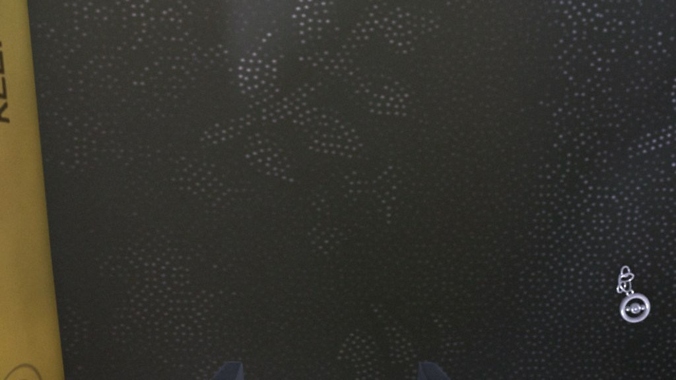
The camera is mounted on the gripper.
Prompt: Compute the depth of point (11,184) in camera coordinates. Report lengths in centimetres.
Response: 18.6

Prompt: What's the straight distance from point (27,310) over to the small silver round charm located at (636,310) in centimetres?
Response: 23.5

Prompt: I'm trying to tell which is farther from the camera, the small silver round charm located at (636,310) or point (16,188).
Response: small silver round charm located at (636,310)

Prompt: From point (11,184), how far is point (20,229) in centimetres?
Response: 1.7

